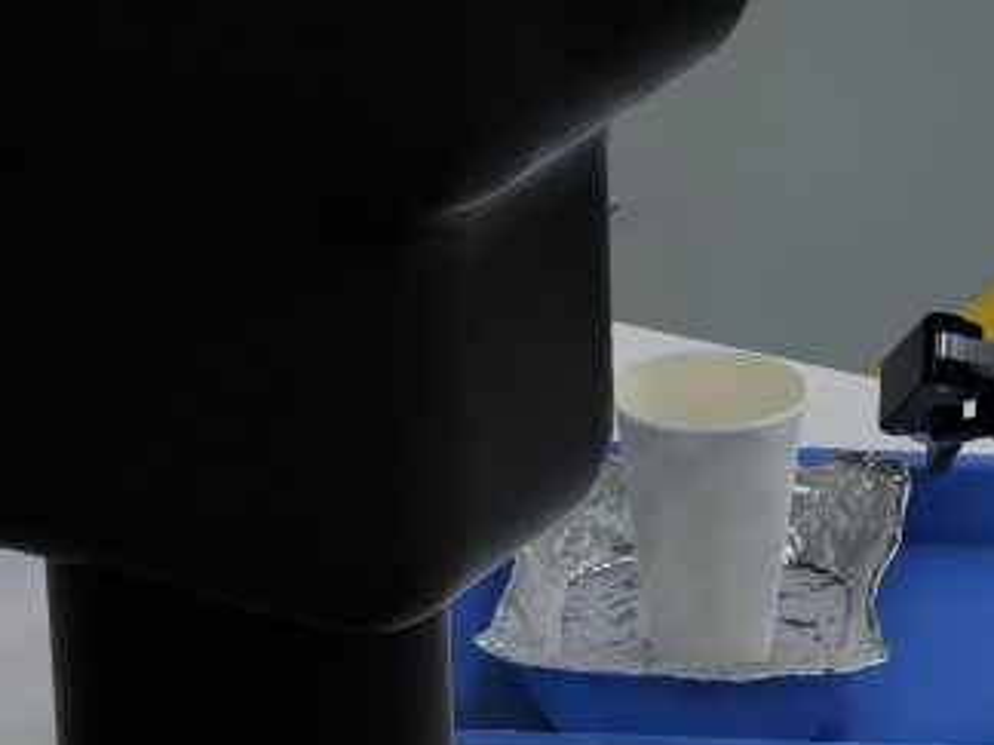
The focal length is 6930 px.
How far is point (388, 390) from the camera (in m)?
2.123
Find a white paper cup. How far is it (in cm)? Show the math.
Pixel: (728, 412)
Opposite edges: (629, 507), (790, 507)
Size in the image = 790 - 629 = 161 px
Physical size ≈ 6.1 cm
Distance = focal length * physical size / size in the image = 6930 * 6.1 / 161 = 262.6 cm
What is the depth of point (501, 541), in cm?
218.7
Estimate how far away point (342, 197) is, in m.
2.073
